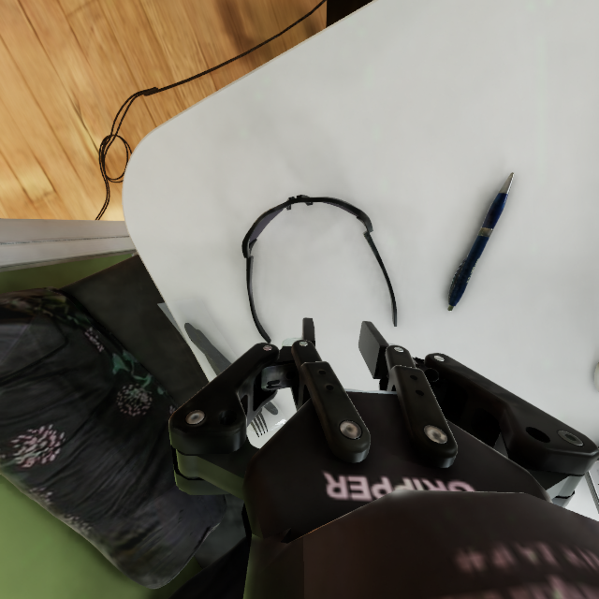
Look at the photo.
[request] Which of the black sunglasses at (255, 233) and the blue pen at (478, 248) is closer to the fingertips of the robot arm?
[reply] The answer is the black sunglasses.
[request] Quick one: gripper-relative move to pixel (443, 53), all three components, in centimeters?
[reply] 10.0 centimetres to the right, 21.5 centimetres up and 11.2 centimetres forward, relative to the hand.
[request] Give me the range from the camera to pixel (394, 18). Report lengths in centimeters.
[reply] Roughly 20.4 centimetres from the viewpoint.
[request] Please report the up or down distance, in the wrist camera image, between the gripper's pointing line and pixel (394, 18). Report lengths in centimeters.
[reply] Just 24.2 centimetres up.
[request] Pixel (395, 310) — depth, in centimeters?
[reply] Estimated at 25.9 centimetres.
[request] How far to the side of the end effector does pixel (394, 18) lie, in centimeters?
[reply] Approximately 5.6 centimetres to the right.
